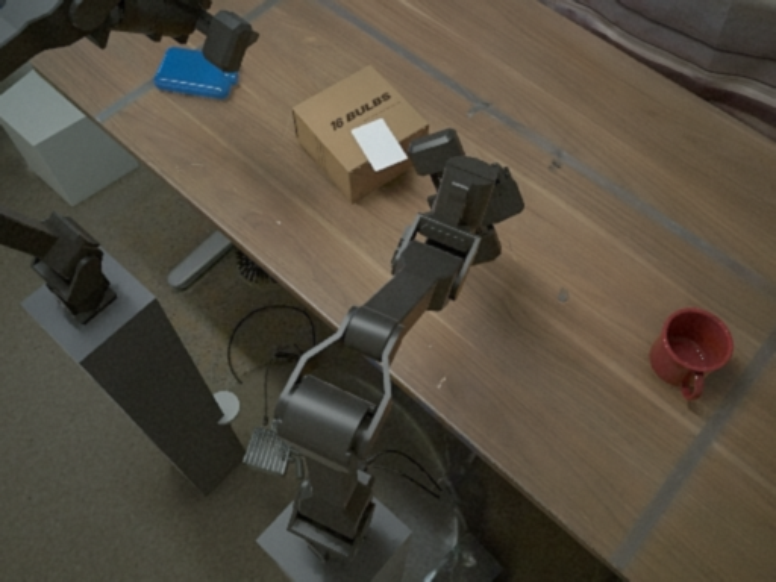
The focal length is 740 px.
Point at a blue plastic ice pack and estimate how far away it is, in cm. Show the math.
Pixel: (193, 70)
Endpoints: (159, 66), (237, 79)
Size in pixels = √((237 − 159)² + (79 − 66)²) = 79 px
Real size ≈ 13.7 cm
Depth = focal length × real size ÷ size in pixels = 740 × 13.7 ÷ 79 = 128.3 cm
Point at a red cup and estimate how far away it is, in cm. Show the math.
Pixel: (691, 334)
Endpoints: (665, 381), (715, 316)
Size in pixels = √((715 − 665)² + (381 − 316)²) = 82 px
Real size ≈ 11.0 cm
Depth = focal length × real size ÷ size in pixels = 740 × 11.0 ÷ 82 = 99.3 cm
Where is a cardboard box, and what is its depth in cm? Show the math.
Pixel: (326, 141)
Endpoints: (324, 89), (398, 174)
Size in pixels = √((398 − 324)² + (174 − 89)²) = 113 px
Real size ≈ 17.6 cm
Depth = focal length × real size ÷ size in pixels = 740 × 17.6 ÷ 113 = 115.3 cm
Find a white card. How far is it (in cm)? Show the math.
Pixel: (381, 144)
Endpoints: (365, 153), (394, 135)
Size in pixels = √((394 − 365)² + (153 − 135)²) = 34 px
Real size ≈ 5.4 cm
Depth = focal length × real size ÷ size in pixels = 740 × 5.4 ÷ 34 = 117.5 cm
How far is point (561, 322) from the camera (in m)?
1.077
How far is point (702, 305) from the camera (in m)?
1.092
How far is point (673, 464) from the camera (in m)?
0.980
